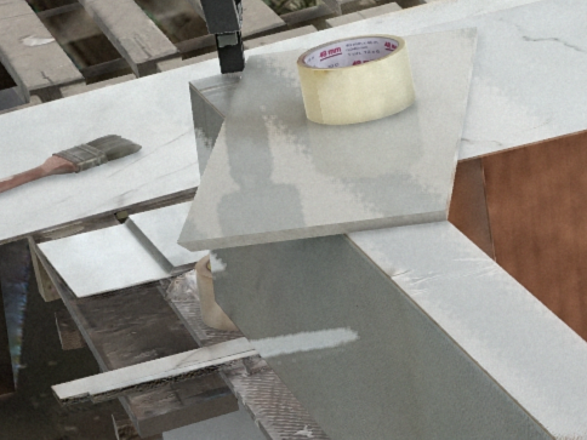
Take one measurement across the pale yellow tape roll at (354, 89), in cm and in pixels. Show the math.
Physical size ≈ 9.0 cm
Edge pixels: (302, 89), (410, 69)
Apparent size = sqrt((410 - 302)^2 + (89 - 69)^2) = 110 px
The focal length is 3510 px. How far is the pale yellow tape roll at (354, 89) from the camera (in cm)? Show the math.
Depth = focal length * physical size / apparent size = 3510 * 9.0 / 110 = 287.2 cm
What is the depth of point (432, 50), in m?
3.017
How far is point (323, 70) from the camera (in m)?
2.836
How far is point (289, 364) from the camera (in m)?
2.863
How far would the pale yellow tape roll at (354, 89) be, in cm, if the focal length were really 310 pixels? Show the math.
Depth = focal length * physical size / apparent size = 310 * 9.0 / 110 = 25.4 cm
